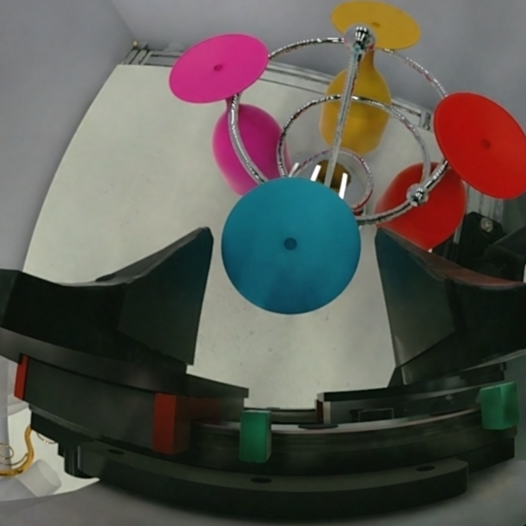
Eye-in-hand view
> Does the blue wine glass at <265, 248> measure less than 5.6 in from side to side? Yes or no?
Yes.
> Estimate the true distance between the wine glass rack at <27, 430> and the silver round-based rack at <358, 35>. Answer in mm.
~500 mm
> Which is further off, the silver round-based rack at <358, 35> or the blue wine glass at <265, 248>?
The blue wine glass is more distant.
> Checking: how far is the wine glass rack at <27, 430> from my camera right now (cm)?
The depth is 19.7 cm.
